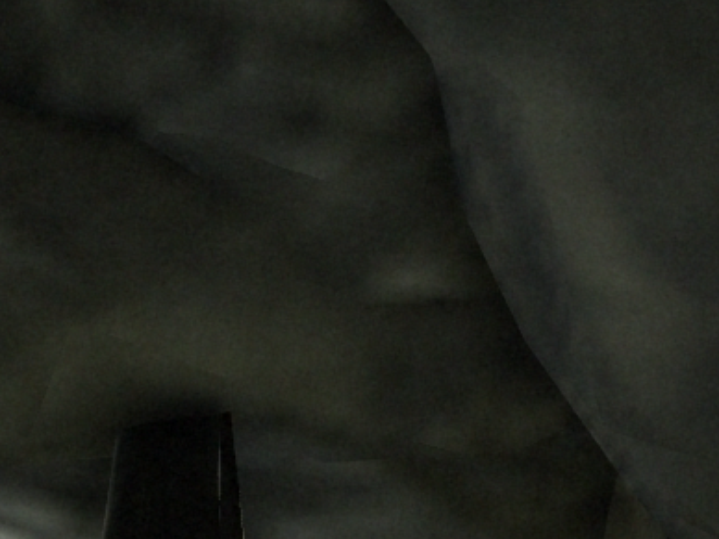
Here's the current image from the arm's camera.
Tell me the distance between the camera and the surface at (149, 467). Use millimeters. Looks like 84 millimeters.
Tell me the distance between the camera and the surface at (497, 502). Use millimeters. Looks like 101 millimeters.
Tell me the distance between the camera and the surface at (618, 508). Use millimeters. Looks like 99 millimeters.
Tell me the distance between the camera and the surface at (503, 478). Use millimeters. Looks like 99 millimeters.
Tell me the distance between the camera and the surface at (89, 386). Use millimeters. Looks like 84 millimeters.
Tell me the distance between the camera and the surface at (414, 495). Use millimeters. Looks like 100 millimeters.
